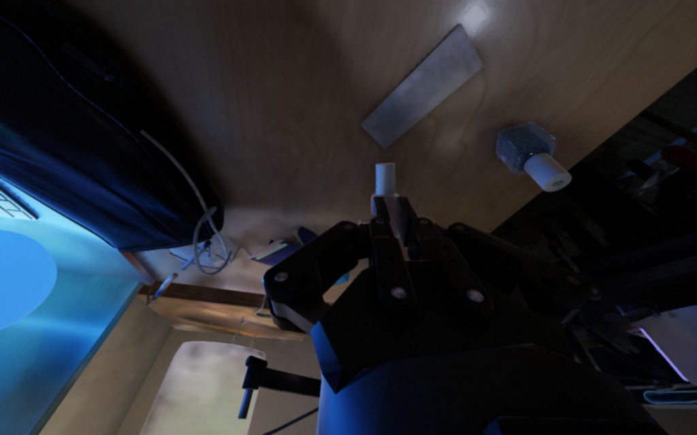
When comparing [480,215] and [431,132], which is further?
[480,215]

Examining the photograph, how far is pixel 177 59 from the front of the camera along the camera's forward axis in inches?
6.45

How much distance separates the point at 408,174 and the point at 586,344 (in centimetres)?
93.2

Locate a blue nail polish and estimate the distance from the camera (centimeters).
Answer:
[521,138], 18.0 centimeters

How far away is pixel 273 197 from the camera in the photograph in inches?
10.54

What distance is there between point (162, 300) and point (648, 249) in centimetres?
109.7

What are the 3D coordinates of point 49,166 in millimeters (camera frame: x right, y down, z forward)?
(-245, -42, 175)

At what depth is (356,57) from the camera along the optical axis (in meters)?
0.160

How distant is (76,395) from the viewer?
2.073ft

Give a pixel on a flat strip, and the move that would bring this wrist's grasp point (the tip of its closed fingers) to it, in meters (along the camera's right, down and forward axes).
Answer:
[448, 64], offset (0.042, -0.106, -0.010)

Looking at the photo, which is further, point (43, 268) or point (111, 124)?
point (43, 268)

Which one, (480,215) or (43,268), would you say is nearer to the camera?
(480,215)

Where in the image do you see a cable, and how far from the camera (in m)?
(197, 232), 0.214 m

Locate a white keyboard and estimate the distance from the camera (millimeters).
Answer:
[12, 203], 262 millimeters

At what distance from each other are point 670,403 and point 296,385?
93.2 centimetres

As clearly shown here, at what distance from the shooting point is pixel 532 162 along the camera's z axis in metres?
0.169

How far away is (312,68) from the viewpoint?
0.166 meters

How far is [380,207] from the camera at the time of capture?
0.483ft

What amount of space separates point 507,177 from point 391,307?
0.244m

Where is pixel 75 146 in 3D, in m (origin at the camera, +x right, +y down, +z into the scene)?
(-0.212, -0.055, 0.166)

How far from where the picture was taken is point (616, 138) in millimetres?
965
